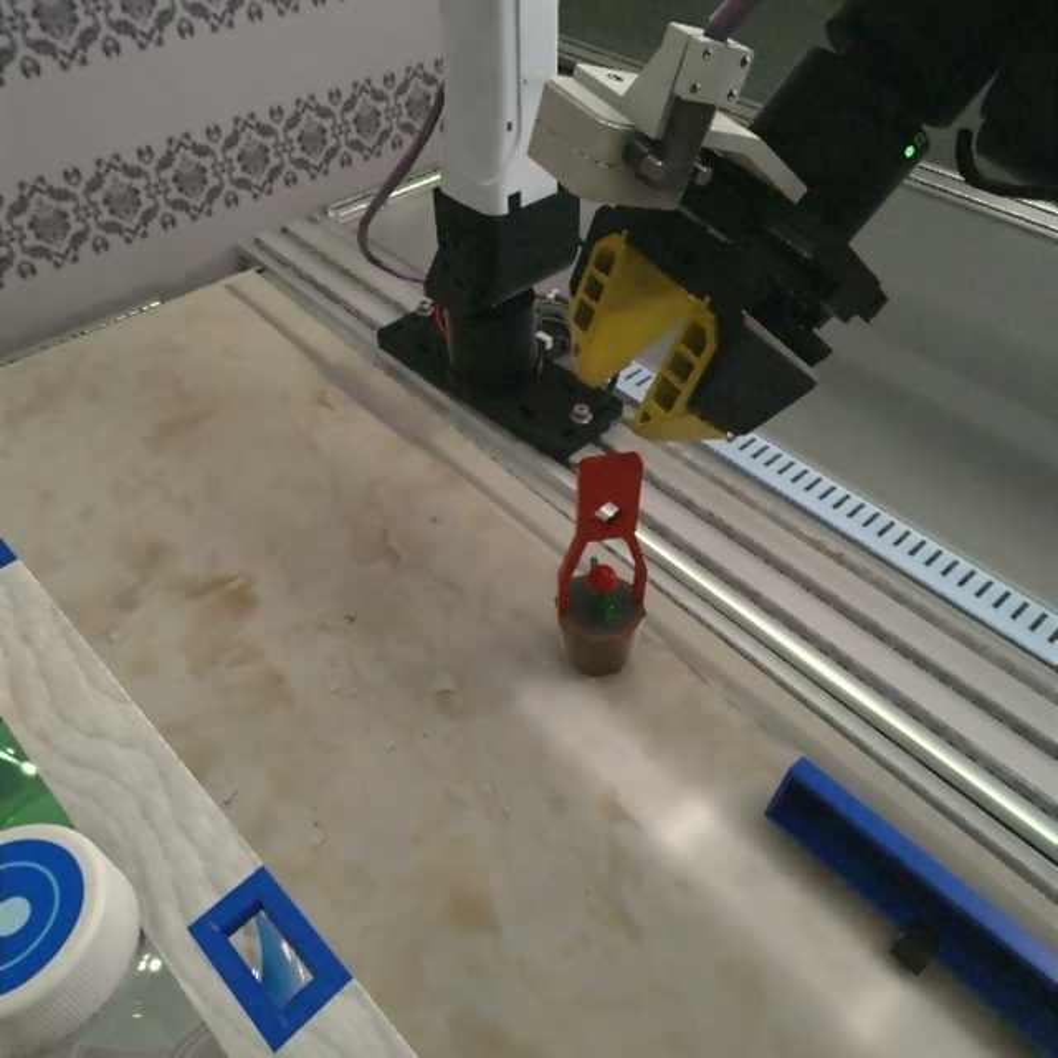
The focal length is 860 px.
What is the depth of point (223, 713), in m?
0.440
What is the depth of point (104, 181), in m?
0.686
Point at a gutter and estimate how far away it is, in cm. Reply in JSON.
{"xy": [967, 934], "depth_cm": 34.8}
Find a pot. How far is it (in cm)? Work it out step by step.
Position in the image: (590, 629)
Edges: (562, 562), (646, 565)
Size in pixels = √((646 − 562)² + (565 − 562)²) = 84 px
Actual size ≈ 4.2 cm
Depth = focal length × actual size ÷ size in pixels = 860 × 4.2 ÷ 84 = 43.0 cm
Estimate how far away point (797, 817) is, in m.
0.385
